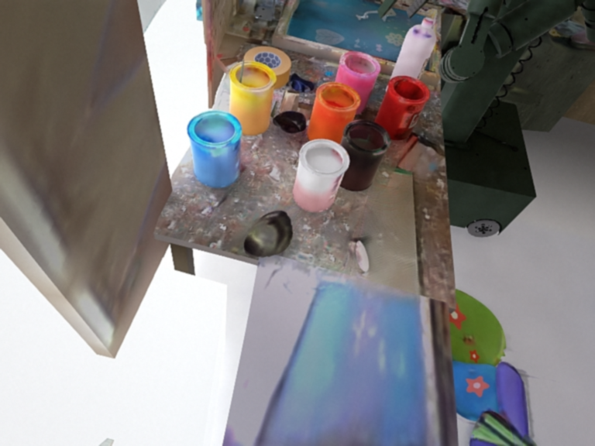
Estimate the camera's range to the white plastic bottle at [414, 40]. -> About 116.1 cm.
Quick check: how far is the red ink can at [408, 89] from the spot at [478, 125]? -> About 74.5 cm.
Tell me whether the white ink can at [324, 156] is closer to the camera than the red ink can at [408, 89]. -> Yes.
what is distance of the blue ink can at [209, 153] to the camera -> About 94.2 cm.
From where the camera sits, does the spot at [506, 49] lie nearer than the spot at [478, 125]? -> Yes.
